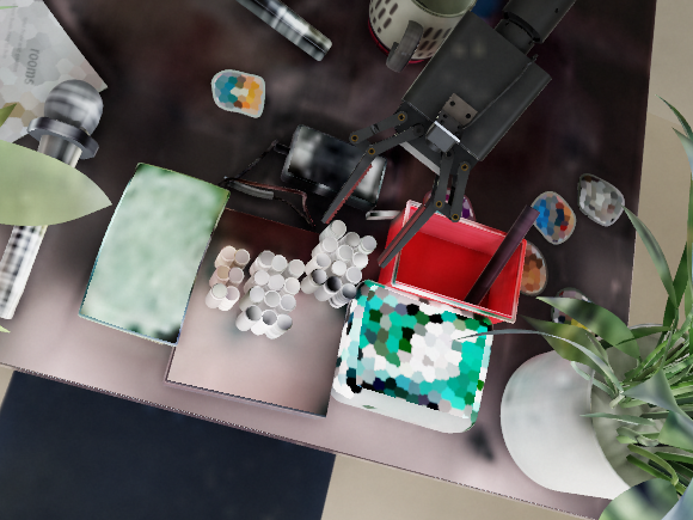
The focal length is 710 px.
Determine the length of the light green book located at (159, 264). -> 6.3 inches
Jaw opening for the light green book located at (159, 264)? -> 3.5 inches
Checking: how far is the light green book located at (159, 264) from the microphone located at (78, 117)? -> 6.1 inches
